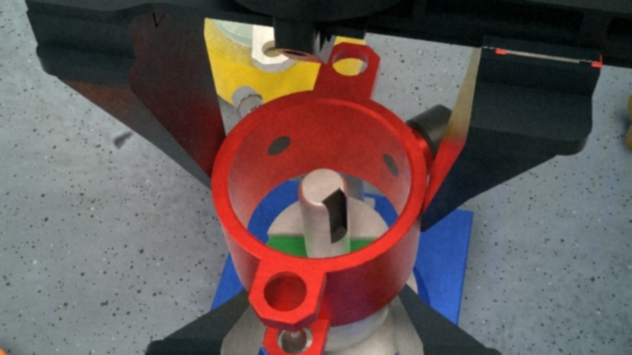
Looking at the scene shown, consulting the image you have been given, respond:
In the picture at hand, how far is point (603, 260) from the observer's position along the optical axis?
1.287 feet

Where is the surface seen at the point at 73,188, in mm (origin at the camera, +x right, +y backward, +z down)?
(-144, -435, 7)

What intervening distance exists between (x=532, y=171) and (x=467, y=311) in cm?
9.7

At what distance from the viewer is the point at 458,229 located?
1.244 feet

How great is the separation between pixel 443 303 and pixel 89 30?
229 millimetres

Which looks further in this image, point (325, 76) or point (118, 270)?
point (118, 270)

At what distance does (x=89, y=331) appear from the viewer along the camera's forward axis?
1.268 ft

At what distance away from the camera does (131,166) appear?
0.441 m

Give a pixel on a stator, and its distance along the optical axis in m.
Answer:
(308, 132), 0.277 m

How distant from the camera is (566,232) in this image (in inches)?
15.85

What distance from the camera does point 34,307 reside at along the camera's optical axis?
395mm

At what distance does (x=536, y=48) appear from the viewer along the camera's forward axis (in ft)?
0.605

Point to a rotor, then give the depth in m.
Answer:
[326,207], 0.256 m

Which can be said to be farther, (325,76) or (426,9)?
(325,76)

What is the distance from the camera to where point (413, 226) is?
9.26 inches

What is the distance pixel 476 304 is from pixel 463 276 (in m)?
0.026

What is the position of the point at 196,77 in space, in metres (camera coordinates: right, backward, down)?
(-0.038, -0.233, -0.032)

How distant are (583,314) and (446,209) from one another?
0.189 m

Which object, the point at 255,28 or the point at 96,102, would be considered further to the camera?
the point at 255,28
